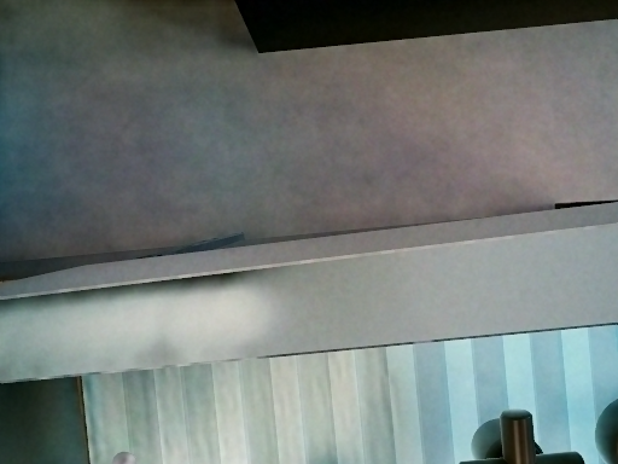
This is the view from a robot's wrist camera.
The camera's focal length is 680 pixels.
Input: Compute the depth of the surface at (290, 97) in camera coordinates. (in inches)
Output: about 29.4 inches
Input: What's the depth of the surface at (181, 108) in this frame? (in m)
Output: about 0.748 meters
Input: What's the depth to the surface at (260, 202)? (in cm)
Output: about 75.0 centimeters
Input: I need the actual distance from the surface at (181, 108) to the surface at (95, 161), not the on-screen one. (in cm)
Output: about 11.1 centimeters
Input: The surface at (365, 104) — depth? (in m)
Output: about 0.747 meters
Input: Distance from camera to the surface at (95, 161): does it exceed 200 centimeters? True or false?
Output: false
